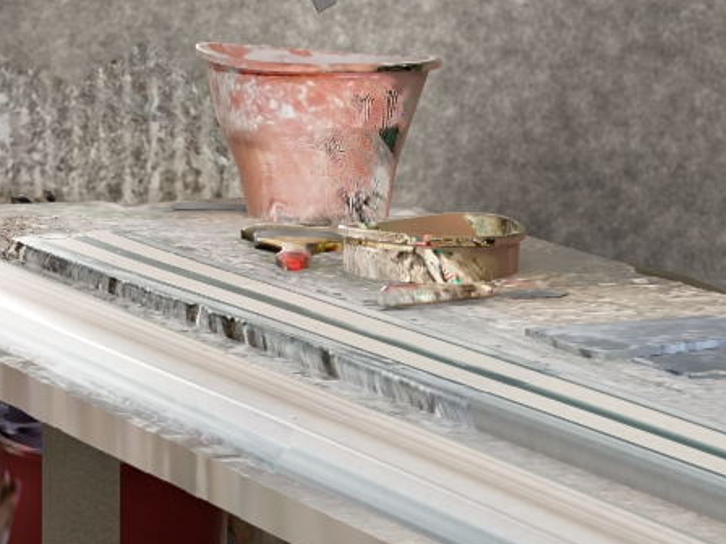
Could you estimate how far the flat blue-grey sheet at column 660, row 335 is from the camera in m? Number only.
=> 3.57
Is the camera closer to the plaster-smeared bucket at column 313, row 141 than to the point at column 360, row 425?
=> no
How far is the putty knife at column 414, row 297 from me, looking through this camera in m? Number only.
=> 3.73
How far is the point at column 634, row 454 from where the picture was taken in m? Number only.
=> 2.99
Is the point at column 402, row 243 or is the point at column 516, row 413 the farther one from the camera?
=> point at column 402, row 243
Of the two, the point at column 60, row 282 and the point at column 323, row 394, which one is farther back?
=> point at column 60, row 282
